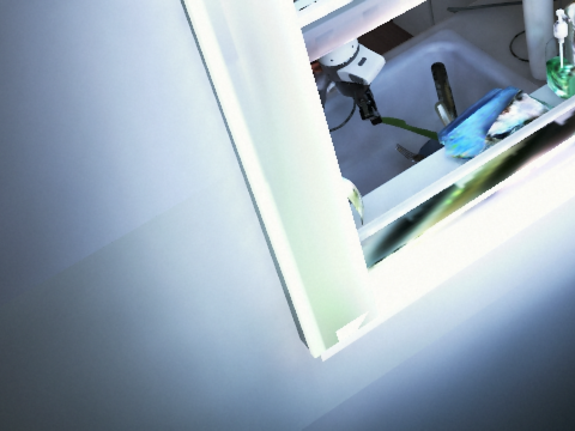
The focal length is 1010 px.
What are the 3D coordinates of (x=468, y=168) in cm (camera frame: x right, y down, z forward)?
(27.7, -7.2, 153.1)

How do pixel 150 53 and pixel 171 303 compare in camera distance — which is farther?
pixel 171 303

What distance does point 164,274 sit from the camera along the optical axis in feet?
4.105

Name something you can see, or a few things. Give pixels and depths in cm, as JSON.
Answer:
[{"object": "green knife", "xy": [401, 125], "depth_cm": 212.9}, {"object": "small soap bottle", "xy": [564, 80], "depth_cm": 164.9}]

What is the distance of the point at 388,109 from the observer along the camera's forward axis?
2.303 metres

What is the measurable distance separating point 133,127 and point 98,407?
1.347ft

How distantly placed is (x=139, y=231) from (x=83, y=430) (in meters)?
0.307

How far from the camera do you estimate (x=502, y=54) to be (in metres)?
2.218

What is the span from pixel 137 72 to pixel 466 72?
1.297 metres

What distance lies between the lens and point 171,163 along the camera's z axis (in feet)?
3.819

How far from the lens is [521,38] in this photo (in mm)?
2242

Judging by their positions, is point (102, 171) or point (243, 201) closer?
point (102, 171)

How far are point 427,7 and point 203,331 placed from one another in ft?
7.965

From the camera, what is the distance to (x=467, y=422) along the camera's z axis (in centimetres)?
183.1

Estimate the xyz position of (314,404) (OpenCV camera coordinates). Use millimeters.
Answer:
(42, 292, 1557)

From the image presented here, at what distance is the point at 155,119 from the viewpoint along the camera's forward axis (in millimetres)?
1119

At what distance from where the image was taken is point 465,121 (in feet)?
5.549

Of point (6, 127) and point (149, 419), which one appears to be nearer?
point (6, 127)
